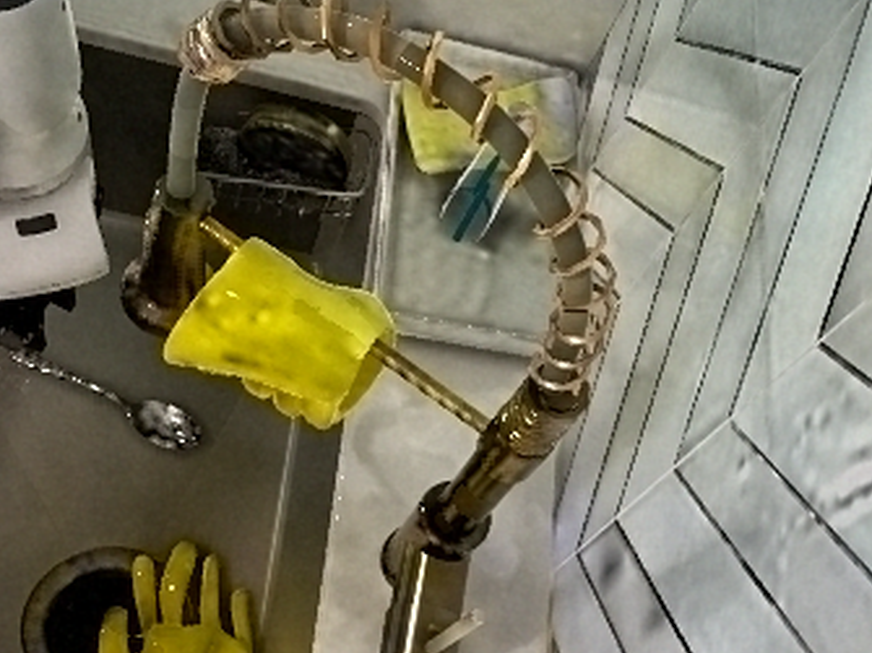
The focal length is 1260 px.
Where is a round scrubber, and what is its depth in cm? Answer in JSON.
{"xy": [290, 131], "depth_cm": 91.0}
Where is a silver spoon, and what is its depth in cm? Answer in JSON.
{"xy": [175, 425], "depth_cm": 103.1}
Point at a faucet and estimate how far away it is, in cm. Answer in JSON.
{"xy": [503, 459], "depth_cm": 61.1}
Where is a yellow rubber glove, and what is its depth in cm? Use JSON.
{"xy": [313, 355], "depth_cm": 62.2}
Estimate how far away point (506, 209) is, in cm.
92.7
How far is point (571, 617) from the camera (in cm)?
77.7
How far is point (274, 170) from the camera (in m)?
0.962
